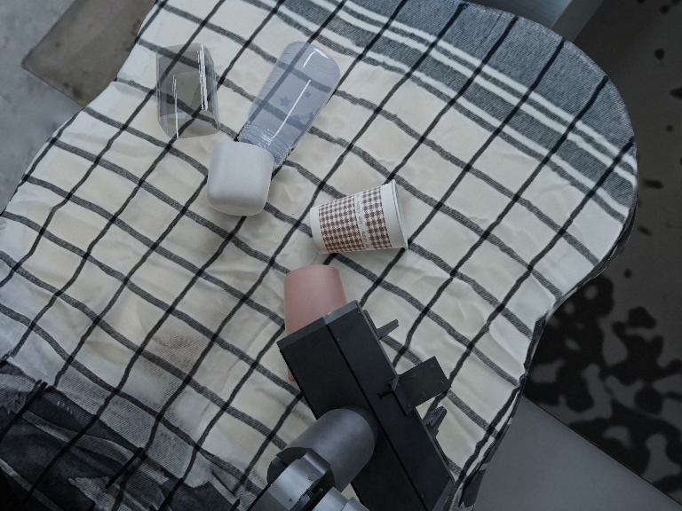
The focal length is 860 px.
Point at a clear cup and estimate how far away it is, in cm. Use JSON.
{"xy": [187, 117], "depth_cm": 98.0}
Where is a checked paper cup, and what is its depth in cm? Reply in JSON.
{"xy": [365, 210], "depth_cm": 86.6}
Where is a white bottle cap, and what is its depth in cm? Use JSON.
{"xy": [230, 188], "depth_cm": 88.5}
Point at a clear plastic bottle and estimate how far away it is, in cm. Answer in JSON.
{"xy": [301, 90], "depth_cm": 90.7}
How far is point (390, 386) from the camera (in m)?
0.638
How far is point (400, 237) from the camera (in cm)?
86.7
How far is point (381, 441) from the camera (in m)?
0.596
